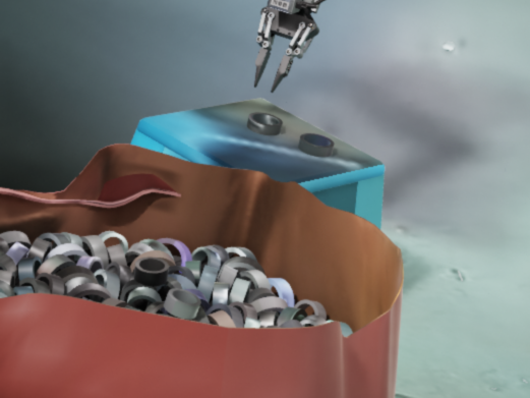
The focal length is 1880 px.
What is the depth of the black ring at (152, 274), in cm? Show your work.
Physical span ~ 3.6 cm
Opposite edges: (134, 271), (168, 271)
Span in pixels = 168 - 134 = 34 px
Depth = focal length * physical span / span in pixels = 1880 * 3.6 / 34 = 199.1 cm
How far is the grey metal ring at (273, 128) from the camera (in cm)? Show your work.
Physical span ~ 5.1 cm
Opposite edges: (248, 120), (281, 127)
Span in pixels = sqrt((281 - 248)**2 + (127 - 120)**2) = 34 px
Depth = focal length * physical span / span in pixels = 1880 * 5.1 / 34 = 282.0 cm
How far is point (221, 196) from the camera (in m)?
2.09
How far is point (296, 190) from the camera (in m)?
2.04
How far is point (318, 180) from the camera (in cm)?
273.0
